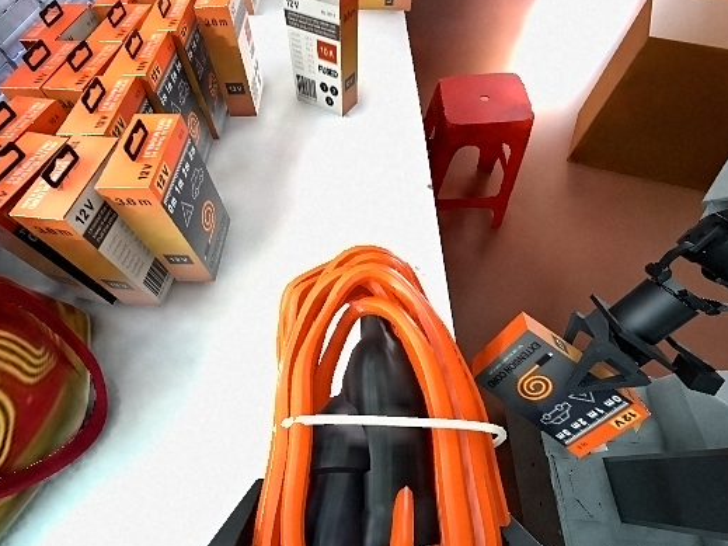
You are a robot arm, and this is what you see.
Say the depth of the upright box seen at [76, 218]. (Unit: inches) No need to be exact. Format: JSON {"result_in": 11}
Say the depth of the extension cord box seen at [542, 372]. (Unit: inches) No need to be exact. Format: JSON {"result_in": 18}
Say the depth of the orange coiled cord seen at [413, 430]. (Unit: inches) No need to be exact. Format: JSON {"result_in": 4}
Say the depth of the surface at [515, 448]. (Unit: inches) No need to be exact. Format: JSON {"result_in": 37}
Say the depth of the surface at [146, 152]. (Unit: inches) No need to be exact. Format: JSON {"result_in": 12}
Say the depth of the surface at [655, 291]. (Unit: inches) No need to be exact. Format: JSON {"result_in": 15}
distance camera the surface at [483, 273]
(Unit: inches) No need to be exact. Format: JSON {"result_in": 53}
